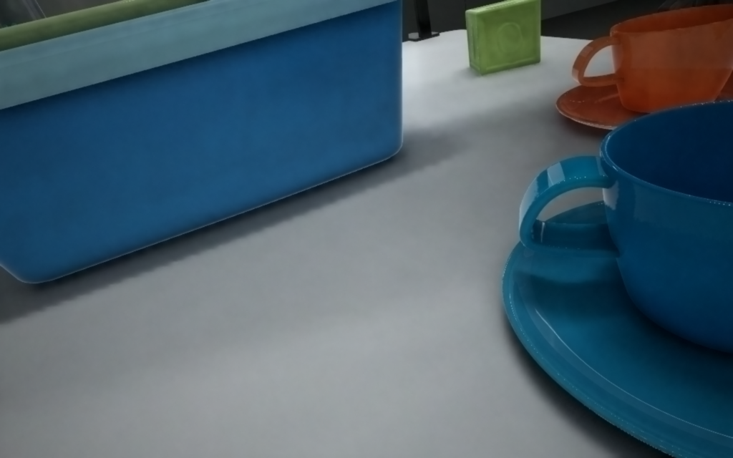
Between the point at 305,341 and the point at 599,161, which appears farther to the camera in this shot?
the point at 305,341

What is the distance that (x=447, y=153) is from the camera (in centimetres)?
23.1

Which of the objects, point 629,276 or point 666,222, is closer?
point 666,222

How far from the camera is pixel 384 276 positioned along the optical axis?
0.472 feet

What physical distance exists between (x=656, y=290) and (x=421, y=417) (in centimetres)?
6.0

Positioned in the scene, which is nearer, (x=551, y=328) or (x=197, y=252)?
(x=551, y=328)

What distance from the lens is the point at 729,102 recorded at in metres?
0.102

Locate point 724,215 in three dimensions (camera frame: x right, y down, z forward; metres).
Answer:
(0.061, -0.002, 0.068)

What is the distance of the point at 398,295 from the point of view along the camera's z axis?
0.437 ft

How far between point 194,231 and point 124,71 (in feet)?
0.283

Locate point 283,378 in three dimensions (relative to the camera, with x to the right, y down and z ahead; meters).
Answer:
(-0.023, 0.042, 0.114)

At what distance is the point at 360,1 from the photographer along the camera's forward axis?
0.179m

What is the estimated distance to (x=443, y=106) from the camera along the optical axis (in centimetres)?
31.6

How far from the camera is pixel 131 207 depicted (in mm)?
191

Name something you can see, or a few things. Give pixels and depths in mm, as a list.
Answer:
- light green cube [510,46]: 363 mm
- orange mug [678,39]: 181 mm

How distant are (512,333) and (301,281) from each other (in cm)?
7.8

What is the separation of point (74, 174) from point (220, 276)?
0.079 m

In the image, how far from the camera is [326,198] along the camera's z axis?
214 millimetres
